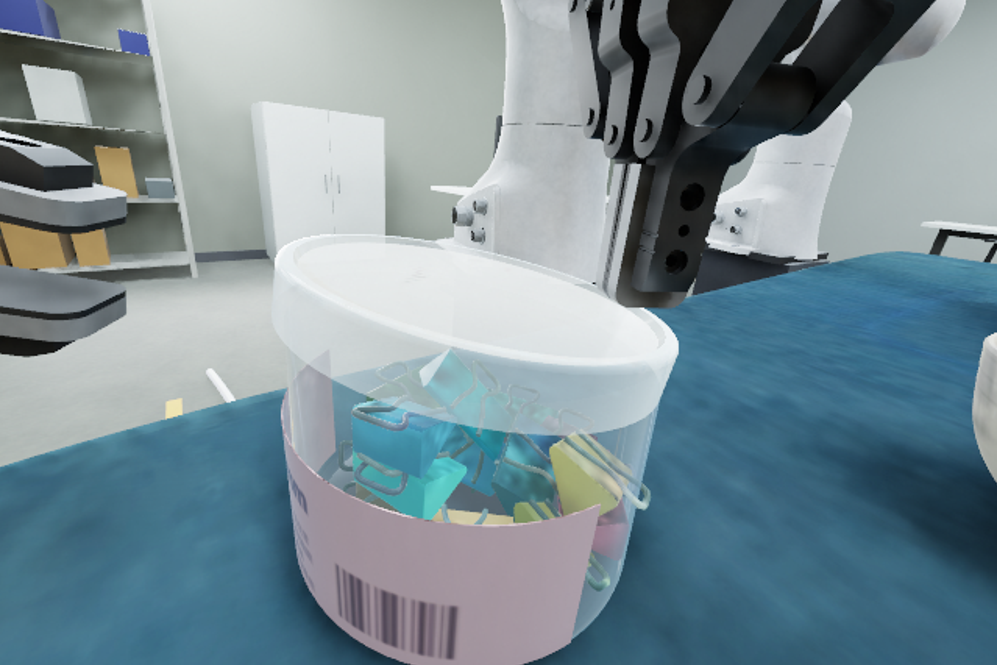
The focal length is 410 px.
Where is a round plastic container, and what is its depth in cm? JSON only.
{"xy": [440, 529], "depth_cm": 7.4}
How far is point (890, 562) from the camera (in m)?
0.126
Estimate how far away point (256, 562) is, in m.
0.111
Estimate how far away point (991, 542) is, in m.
0.137
